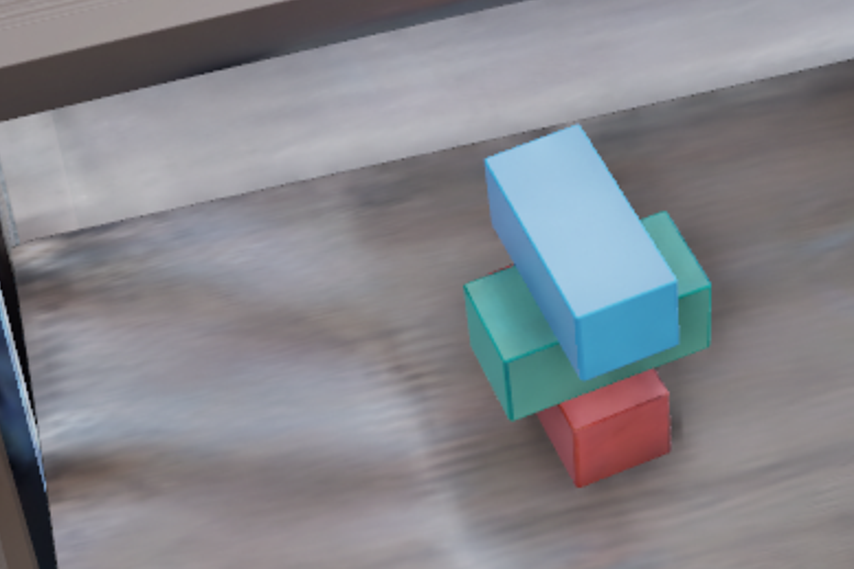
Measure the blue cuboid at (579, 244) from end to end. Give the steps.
True size ≈ 6.6 cm
Opposite edges: (523, 145), (644, 357)
Size in the image = √((644 - 523)² + (357 - 145)²) = 244 px
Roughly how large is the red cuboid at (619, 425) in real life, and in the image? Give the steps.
True size ≈ 3.5 cm
Opposite edges: (557, 450), (669, 407)
Size in the image = √((669 - 557)² + (450 - 407)²) = 120 px
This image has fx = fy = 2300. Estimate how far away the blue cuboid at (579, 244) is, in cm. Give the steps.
Depth = focal length × true size / size in the image = 2300 × 6.6 / 244 = 62.2 cm
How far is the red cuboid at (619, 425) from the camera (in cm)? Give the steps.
Depth = focal length × true size / size in the image = 2300 × 3.5 / 120 = 67.1 cm
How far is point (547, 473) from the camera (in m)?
0.65
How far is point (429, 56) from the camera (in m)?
0.74
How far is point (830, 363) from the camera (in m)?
0.66
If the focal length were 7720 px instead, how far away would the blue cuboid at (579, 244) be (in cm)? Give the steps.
Depth = focal length × true size / size in the image = 7720 × 6.6 / 244 = 208.8 cm
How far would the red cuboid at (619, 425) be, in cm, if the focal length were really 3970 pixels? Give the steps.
Depth = focal length × true size / size in the image = 3970 × 3.5 / 120 = 115.8 cm
